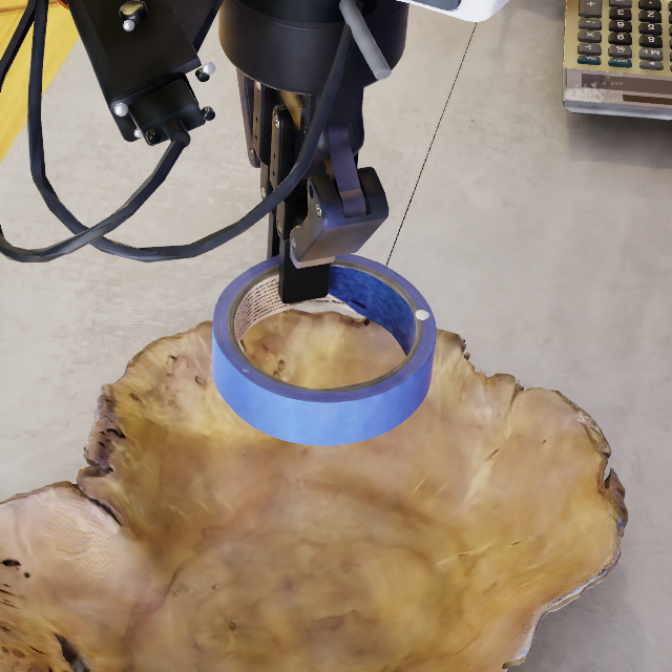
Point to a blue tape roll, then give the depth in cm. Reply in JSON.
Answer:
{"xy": [230, 374], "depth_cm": 84.1}

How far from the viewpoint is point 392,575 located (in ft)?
2.90

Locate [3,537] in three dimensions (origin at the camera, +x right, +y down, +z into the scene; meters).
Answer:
(-0.139, 0.084, 0.853)

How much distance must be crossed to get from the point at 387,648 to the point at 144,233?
1.005 feet

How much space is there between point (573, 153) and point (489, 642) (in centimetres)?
38.3

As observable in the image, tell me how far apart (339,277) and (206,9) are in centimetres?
19.8

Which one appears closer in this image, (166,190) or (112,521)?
(112,521)

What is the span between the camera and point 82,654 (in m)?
0.83

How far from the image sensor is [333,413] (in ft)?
2.72

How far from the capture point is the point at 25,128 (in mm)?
1129

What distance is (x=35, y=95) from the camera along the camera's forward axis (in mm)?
734

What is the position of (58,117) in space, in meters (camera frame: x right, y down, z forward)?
(-0.155, -0.122, 1.137)

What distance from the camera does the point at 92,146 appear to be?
3.669 ft

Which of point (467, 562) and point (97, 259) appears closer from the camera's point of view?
point (467, 562)

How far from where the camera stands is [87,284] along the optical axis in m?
1.03

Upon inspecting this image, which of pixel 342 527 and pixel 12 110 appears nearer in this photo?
pixel 342 527

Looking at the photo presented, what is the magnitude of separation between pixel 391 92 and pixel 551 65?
9.9 cm

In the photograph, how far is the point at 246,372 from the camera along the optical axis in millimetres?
834
